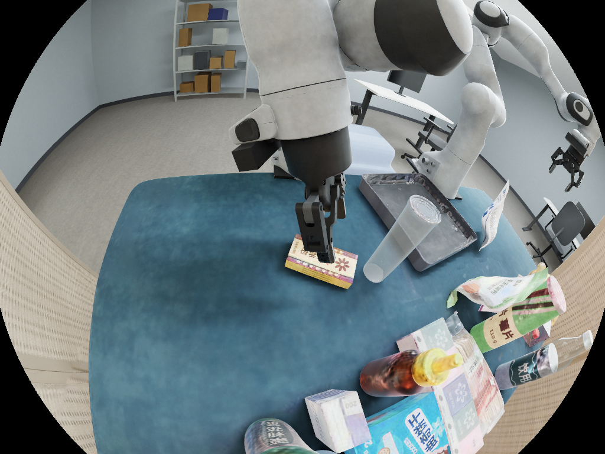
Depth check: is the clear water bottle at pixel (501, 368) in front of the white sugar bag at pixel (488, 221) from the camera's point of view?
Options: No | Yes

Yes

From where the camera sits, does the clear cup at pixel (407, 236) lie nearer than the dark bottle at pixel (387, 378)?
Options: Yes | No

No

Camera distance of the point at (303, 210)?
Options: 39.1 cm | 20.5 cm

20.5 cm

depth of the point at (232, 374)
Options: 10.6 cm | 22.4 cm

22.4 cm

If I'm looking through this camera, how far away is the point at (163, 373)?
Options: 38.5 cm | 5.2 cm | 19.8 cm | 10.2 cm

19.8 cm

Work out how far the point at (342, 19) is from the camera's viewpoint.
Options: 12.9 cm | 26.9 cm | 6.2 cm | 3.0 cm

12.9 cm

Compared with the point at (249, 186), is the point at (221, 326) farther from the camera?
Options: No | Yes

No

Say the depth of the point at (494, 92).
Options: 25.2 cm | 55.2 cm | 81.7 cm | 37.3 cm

37.3 cm

